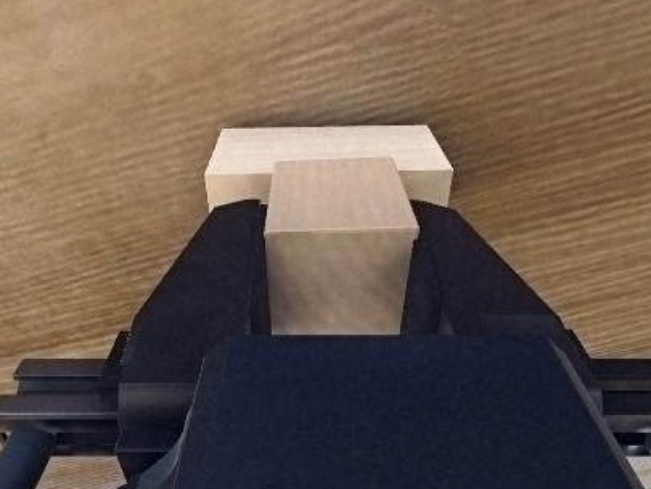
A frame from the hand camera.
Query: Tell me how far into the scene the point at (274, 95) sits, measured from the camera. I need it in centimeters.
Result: 13.0
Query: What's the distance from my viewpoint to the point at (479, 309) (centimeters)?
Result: 7.1
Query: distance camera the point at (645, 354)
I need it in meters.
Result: 0.206
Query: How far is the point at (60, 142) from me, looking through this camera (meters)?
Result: 0.135
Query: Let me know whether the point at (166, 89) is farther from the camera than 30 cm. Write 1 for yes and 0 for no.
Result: 0
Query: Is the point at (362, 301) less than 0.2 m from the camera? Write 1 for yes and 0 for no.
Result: 1
